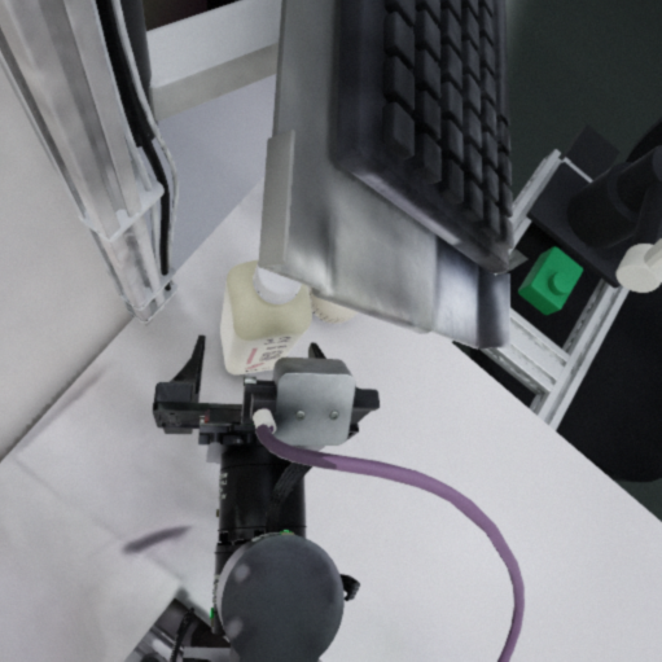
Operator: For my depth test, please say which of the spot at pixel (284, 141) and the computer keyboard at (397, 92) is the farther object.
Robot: computer keyboard at (397, 92)
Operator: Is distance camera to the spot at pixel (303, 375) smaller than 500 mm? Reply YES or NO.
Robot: YES
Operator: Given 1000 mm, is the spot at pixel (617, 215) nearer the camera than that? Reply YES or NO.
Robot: YES
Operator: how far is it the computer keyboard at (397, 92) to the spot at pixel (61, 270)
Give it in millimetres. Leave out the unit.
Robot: 253
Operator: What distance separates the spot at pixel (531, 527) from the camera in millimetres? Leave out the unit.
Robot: 552
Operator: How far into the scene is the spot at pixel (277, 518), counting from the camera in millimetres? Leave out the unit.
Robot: 275
